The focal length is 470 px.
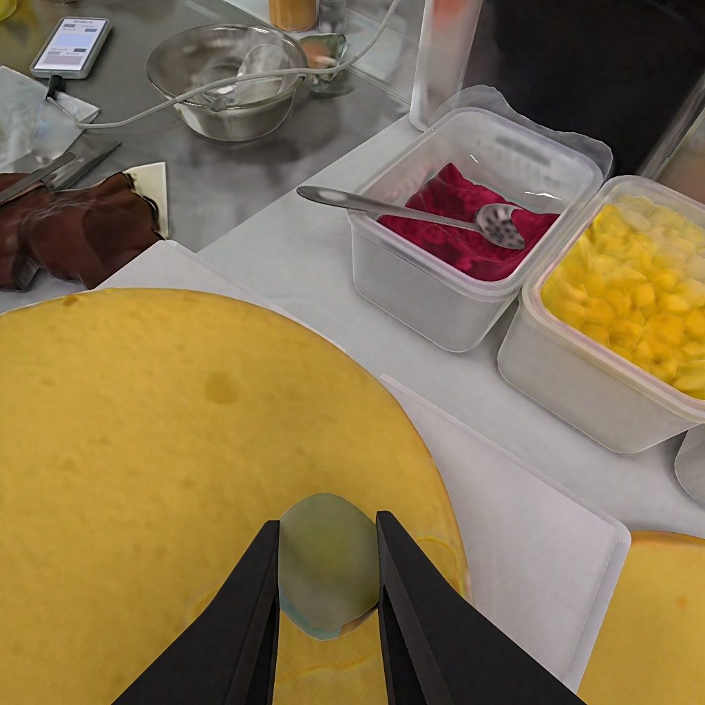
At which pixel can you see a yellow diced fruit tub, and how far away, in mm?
(641, 423), 343 mm

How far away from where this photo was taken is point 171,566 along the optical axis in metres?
0.145

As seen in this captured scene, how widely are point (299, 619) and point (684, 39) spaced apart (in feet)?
1.573

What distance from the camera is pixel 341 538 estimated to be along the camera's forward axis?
102mm

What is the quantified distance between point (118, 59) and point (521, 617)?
83.5cm

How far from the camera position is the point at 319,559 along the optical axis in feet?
0.325

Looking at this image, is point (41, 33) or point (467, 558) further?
point (41, 33)

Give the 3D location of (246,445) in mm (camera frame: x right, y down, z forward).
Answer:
(-37, 33, 167)

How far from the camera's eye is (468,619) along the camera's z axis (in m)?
0.065

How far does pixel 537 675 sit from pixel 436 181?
1.576ft

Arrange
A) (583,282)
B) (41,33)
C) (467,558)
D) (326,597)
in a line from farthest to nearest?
(41,33), (583,282), (467,558), (326,597)

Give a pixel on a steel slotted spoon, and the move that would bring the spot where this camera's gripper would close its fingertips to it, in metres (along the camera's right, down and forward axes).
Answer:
(499, 230), offset (0.153, -0.164, 0.368)

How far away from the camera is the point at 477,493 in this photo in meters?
0.219

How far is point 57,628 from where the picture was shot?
135 millimetres

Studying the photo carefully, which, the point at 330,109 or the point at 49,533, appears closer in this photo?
the point at 49,533

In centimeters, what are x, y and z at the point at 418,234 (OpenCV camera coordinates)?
(6.3, -11.3, 45.2)

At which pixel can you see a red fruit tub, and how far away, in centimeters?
[500,146], 42.1 centimeters

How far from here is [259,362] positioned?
0.185 m

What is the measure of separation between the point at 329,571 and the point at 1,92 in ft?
2.631

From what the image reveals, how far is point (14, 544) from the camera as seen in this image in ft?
0.477
